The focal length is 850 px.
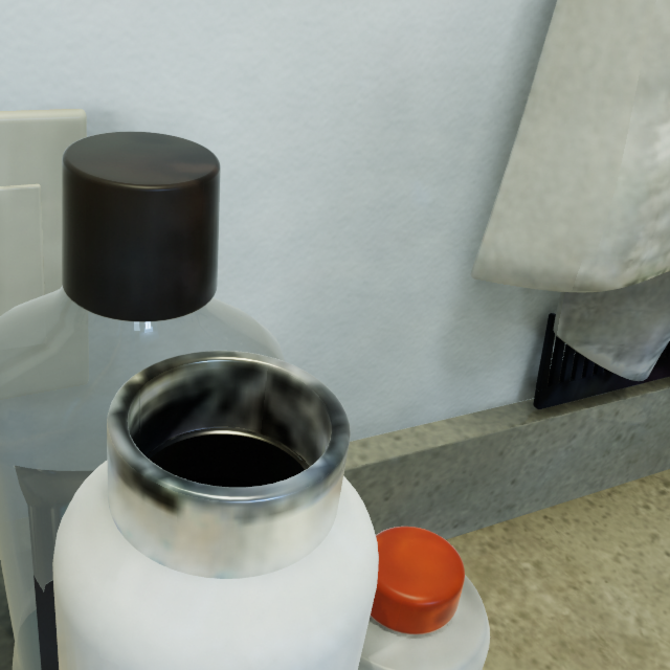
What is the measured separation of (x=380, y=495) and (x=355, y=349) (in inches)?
3.41

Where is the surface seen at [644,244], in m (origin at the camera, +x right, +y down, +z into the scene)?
(0.128, -0.037, 0.352)

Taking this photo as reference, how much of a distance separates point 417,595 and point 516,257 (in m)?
0.164

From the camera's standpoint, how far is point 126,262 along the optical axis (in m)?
0.234

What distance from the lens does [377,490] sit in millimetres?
448

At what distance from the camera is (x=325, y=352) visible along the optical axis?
0.408 m

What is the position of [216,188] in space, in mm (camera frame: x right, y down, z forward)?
(-34, -41, 242)

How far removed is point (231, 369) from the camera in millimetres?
193

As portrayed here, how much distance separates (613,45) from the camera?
12.87 inches

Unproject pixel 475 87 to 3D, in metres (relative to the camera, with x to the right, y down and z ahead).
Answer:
(0.060, -0.106, 0.366)

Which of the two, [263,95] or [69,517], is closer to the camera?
[69,517]

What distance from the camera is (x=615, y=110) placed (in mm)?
332

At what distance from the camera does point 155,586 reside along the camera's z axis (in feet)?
0.540

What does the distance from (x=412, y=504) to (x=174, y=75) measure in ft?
0.881

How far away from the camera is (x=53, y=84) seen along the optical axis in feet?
0.930

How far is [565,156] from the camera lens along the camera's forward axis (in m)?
0.346

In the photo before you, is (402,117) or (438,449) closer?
(402,117)

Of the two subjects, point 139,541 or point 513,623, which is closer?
point 139,541

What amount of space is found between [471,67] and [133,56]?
0.475 ft

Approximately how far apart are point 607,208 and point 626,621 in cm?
25.0

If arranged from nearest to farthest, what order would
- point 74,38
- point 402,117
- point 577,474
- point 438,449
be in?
1. point 74,38
2. point 402,117
3. point 438,449
4. point 577,474

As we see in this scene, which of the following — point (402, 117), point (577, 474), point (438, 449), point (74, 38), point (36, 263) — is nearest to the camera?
point (74, 38)

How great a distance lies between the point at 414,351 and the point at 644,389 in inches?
6.93
